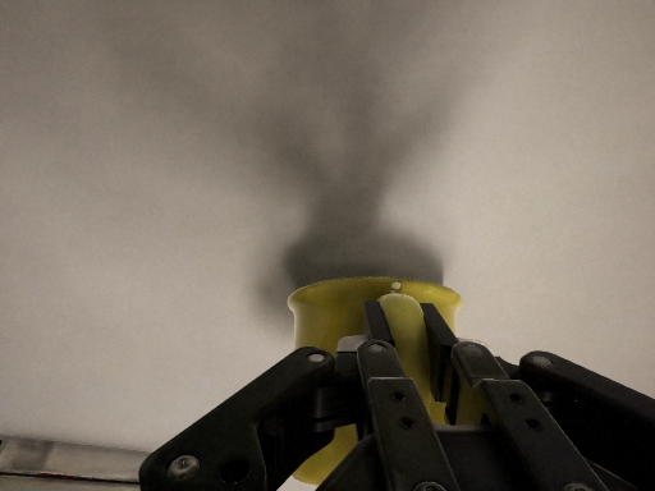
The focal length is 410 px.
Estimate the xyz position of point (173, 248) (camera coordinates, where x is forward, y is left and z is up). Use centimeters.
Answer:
(22.2, 8.4, -0.2)

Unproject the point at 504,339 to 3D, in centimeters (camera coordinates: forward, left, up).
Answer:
(29.8, -12.9, -6.8)

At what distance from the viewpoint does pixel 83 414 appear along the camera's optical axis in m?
0.399

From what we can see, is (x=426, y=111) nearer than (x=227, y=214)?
Yes

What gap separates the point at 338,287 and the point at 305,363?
8.0 cm

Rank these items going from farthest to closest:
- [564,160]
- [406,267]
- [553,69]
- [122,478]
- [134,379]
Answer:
[122,478] > [134,379] > [406,267] > [564,160] > [553,69]

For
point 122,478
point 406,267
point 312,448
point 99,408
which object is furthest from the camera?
point 122,478

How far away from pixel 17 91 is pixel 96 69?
34 mm

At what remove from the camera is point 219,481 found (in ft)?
0.246

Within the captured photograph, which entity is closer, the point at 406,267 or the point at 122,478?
the point at 406,267

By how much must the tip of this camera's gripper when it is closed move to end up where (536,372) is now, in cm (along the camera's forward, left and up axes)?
(-5.6, -2.9, -0.3)

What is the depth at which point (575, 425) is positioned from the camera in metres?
0.116

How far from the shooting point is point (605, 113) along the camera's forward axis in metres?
0.165

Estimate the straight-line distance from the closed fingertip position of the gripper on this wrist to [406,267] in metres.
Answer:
0.071

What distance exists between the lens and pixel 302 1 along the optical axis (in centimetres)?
13.4

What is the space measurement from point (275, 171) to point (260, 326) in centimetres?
13.4

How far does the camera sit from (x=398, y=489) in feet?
0.226

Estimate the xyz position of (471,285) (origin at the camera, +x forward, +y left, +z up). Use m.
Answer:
(0.249, -0.088, -0.025)

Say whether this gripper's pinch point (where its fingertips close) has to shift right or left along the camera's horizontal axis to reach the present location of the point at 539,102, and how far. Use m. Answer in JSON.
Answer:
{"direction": "right", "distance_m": 0.054}

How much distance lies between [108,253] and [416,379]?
6.99 inches

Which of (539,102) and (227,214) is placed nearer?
(539,102)

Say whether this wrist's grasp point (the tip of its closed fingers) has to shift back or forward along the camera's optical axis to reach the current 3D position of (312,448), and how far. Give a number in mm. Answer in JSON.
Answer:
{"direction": "back", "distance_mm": 55}

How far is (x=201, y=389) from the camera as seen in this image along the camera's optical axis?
0.357 metres

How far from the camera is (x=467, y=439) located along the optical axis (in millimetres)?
90

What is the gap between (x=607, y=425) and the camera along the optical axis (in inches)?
4.03

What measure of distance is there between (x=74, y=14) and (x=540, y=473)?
0.181 meters

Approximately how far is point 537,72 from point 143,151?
0.527 ft
